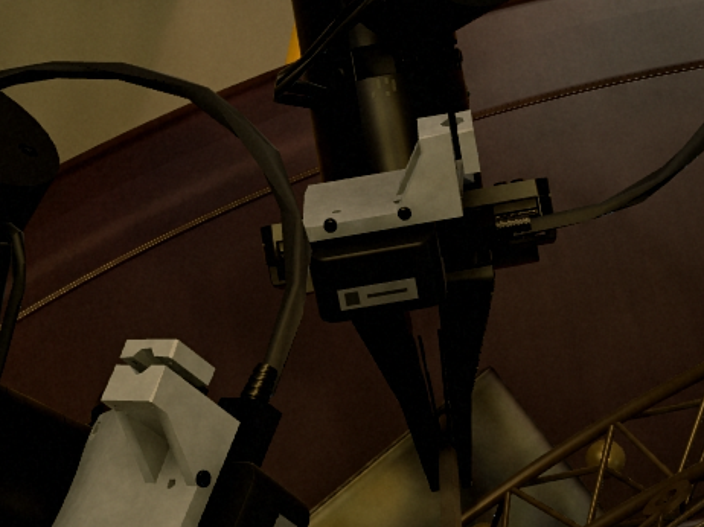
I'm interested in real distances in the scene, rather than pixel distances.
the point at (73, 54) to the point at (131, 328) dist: 105.4 cm
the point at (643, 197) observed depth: 72.1 cm
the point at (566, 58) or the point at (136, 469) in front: The point at (136, 469)
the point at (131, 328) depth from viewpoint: 103.4 cm
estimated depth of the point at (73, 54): 205.3 cm
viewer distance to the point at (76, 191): 107.5 cm
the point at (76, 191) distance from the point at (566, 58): 24.9 cm
